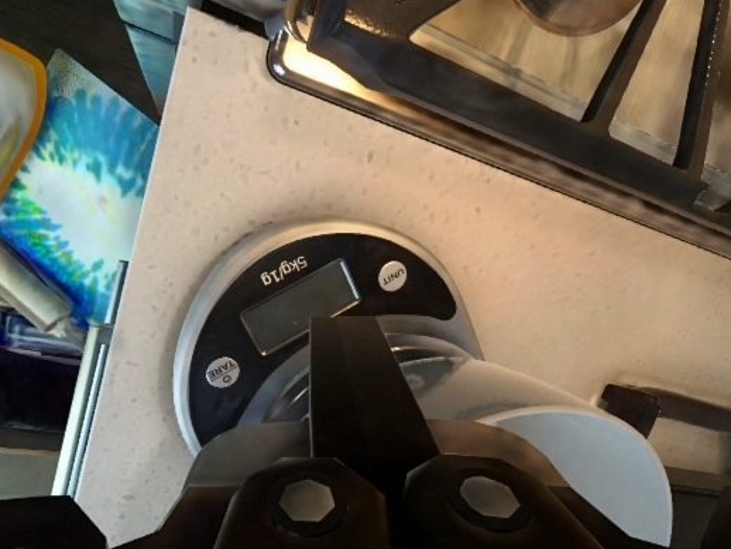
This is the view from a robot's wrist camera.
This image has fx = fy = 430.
**Question:** From the camera's perspective on the wrist, up or down to point at the panel at (x=158, y=65)?
**Answer:** up

**Question:** Please report the distance between the fingertips and the drawer at (x=85, y=381). (in centimeters)
**Answer:** 24.9

**Question:** Give the fingertip-relative position of the point at (x=222, y=405), gripper frame. (in centimeters)
**Answer:** 4.4 left, 7.3 down and 10.6 forward

